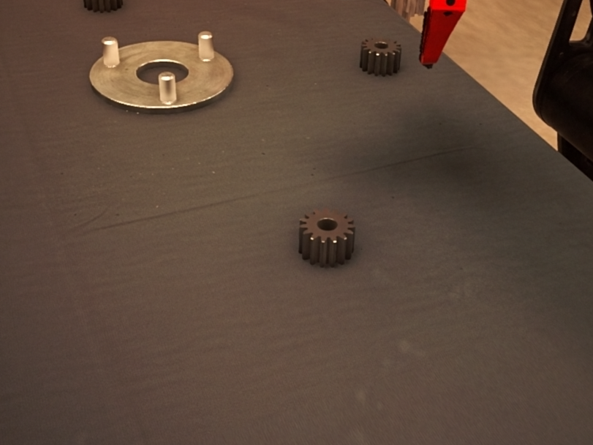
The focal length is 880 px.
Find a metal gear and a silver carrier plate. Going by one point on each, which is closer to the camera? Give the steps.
Metal gear: at (327, 230), depth ≈ 65.7 cm
Silver carrier plate: at (127, 61), depth ≈ 87.9 cm
Comparison: 65.7 < 87.9
Closer: metal gear
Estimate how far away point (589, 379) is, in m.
0.59
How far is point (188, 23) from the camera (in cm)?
97.7
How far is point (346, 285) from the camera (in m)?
0.65
